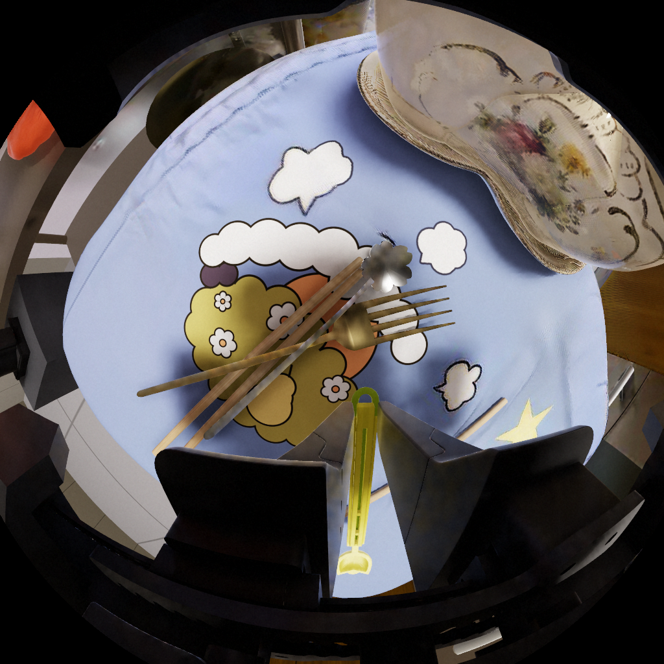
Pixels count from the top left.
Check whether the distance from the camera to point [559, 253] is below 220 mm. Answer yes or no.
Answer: Yes.
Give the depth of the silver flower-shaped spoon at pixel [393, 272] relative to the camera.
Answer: 138 mm.
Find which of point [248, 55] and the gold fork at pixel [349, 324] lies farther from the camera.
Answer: Point [248, 55].
